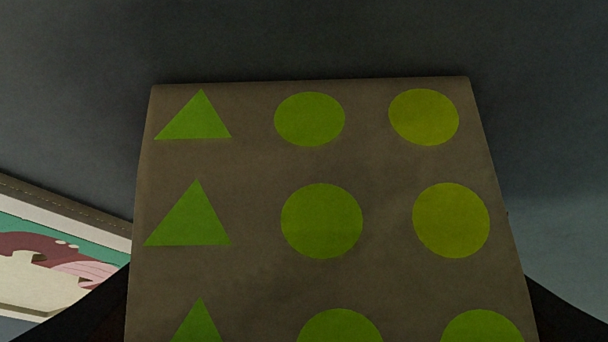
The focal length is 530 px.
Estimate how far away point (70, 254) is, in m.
0.15
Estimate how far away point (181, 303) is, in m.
0.07
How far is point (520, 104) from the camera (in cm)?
10.2
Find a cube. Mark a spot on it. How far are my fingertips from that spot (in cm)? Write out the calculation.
Where the fingertips would meet: pixel (315, 261), depth: about 11.9 cm
Cube: pixel (327, 281), depth: about 7.5 cm
Forward = object depth - fingertip depth = 7.5 - 11.9 = -4.4 cm
Right of the fingertips: about 0.1 cm
Down from the fingertips: about -0.5 cm
Total distance = sqrt(forward^2 + right^2 + down^2) = sqrt((-4.4)^2 + 0.1^2 + (-0.5)^2) = 4.4 cm
